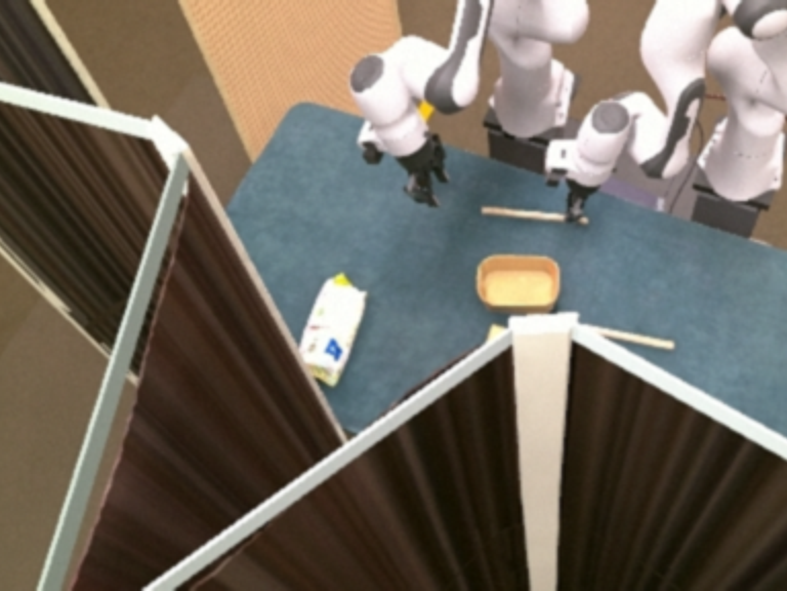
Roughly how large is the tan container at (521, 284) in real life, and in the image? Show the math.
True size ≈ 17.0 cm
Opposite edges: (477, 285), (558, 285)
Size in the image = 558 − 477 = 81 px
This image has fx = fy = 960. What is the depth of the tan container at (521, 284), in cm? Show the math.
Depth = focal length × true size / size in the image = 960 × 17.0 / 81 = 201.5 cm
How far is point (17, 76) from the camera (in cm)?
164.3
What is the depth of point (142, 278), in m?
0.90
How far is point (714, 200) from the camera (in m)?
2.11
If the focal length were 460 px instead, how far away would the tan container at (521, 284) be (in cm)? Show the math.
Depth = focal length × true size / size in the image = 460 × 17.0 / 81 = 96.5 cm
